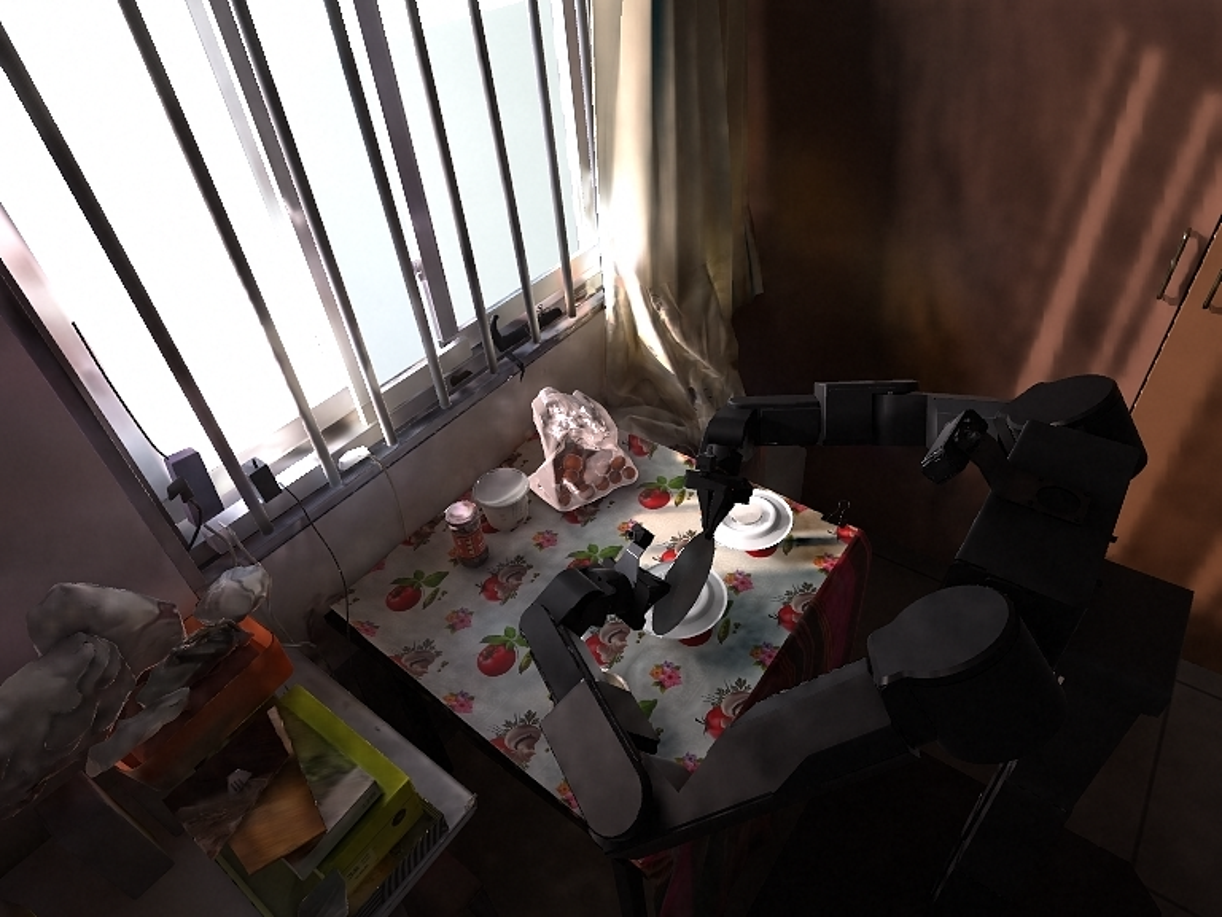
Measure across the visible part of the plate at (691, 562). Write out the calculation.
True span ≈ 16.9 cm
Edge pixels: (657, 635), (705, 540)
Span in the image = √((705 - 657)² + (635 - 540)²) = 106 px
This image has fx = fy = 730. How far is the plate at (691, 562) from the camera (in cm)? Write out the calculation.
Depth = focal length × true span / span in the image = 730 × 16.9 / 106 = 116.4 cm
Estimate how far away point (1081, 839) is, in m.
1.43
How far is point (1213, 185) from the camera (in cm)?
138.4
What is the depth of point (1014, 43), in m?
1.45
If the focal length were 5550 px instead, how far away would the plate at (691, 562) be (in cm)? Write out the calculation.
Depth = focal length × true span / span in the image = 5550 × 16.9 / 106 = 884.9 cm
